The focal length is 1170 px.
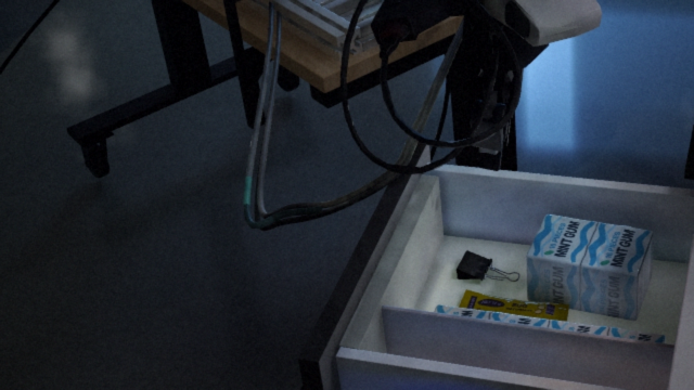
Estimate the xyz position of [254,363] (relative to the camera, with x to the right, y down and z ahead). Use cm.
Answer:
(-17.4, 31.6, 220.0)

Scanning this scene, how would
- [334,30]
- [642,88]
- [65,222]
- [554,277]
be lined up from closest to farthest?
[554,277] < [334,30] < [65,222] < [642,88]

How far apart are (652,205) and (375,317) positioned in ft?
1.03

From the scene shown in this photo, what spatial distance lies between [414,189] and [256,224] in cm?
17.0

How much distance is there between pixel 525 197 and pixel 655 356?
0.27 meters

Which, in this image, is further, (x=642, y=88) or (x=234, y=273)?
(x=642, y=88)

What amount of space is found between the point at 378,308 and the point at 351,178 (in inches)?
62.43

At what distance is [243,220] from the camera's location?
101.44 inches

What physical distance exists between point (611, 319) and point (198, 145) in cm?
182.4

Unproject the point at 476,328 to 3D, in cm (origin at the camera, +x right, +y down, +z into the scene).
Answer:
(11.7, 12.0, 105.6)

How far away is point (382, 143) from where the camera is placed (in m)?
2.76

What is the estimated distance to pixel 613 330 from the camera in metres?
1.07

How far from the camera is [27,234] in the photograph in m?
2.63

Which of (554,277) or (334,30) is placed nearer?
(554,277)

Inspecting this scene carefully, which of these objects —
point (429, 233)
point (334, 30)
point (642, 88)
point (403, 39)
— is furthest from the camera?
point (642, 88)

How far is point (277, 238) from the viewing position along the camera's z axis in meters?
2.51

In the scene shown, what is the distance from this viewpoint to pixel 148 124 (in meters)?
2.96

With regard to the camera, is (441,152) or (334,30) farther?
(441,152)

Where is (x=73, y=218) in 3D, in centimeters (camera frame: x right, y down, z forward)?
(-62.0, 5.3, 266.0)

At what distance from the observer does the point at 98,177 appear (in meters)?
2.74

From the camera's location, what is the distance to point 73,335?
2.33 m

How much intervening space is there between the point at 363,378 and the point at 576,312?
252 millimetres

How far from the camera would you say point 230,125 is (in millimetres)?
2911
